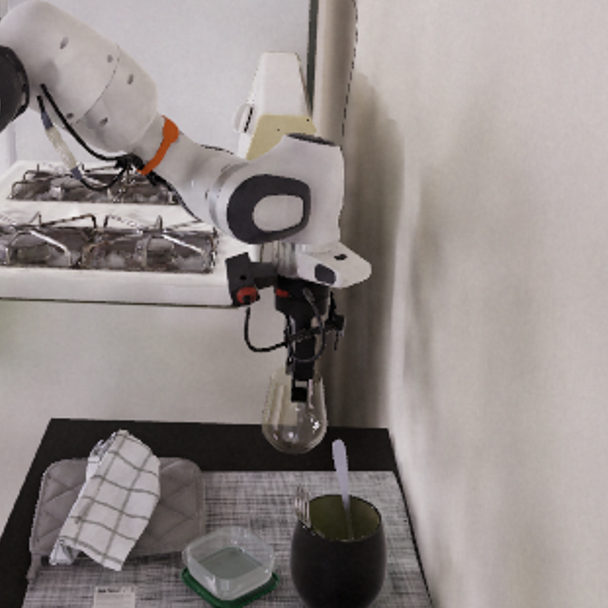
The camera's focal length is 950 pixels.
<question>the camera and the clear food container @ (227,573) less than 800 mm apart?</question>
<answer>Nope</answer>
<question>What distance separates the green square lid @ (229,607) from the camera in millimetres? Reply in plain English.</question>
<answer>That's 1037 mm.</answer>
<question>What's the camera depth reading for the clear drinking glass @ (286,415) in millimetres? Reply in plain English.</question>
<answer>It's about 1288 mm away.</answer>
